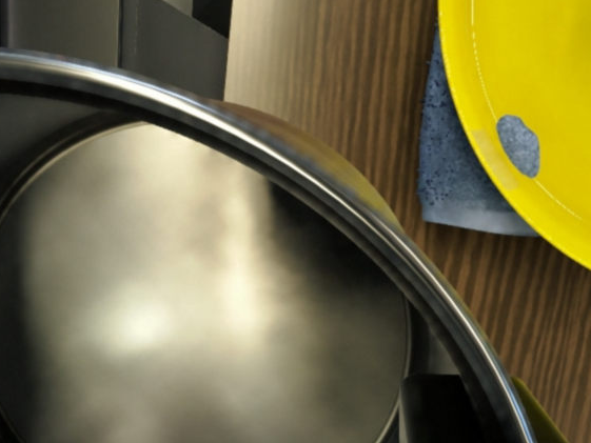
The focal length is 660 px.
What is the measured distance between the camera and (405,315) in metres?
0.122

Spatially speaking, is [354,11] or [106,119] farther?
[354,11]

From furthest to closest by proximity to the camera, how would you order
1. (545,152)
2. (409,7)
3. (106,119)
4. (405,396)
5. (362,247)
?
(409,7) → (545,152) → (106,119) → (405,396) → (362,247)

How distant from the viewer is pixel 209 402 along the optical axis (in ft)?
0.419

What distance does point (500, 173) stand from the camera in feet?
0.648

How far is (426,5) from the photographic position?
0.760 ft

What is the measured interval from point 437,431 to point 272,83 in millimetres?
191

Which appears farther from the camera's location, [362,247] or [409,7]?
[409,7]

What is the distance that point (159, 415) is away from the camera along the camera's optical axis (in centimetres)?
12.9

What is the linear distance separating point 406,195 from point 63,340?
0.147 m

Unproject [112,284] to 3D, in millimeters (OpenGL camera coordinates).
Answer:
(-34, -12, -125)

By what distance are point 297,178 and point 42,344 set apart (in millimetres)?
96

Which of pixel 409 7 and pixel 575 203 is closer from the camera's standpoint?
pixel 575 203

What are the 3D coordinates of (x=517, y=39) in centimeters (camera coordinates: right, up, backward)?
(6.9, 5.7, -20.2)

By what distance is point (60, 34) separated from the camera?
0.691 feet

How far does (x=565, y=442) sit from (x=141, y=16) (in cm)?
48.1

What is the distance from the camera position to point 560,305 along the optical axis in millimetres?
245

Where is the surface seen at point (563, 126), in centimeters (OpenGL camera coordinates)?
(8.5, 3.0, -20.5)

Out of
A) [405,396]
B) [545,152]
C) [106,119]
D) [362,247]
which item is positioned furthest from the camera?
[545,152]

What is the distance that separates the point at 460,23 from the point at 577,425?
0.532ft

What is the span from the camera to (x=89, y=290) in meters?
0.126

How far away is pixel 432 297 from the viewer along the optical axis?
0.050m
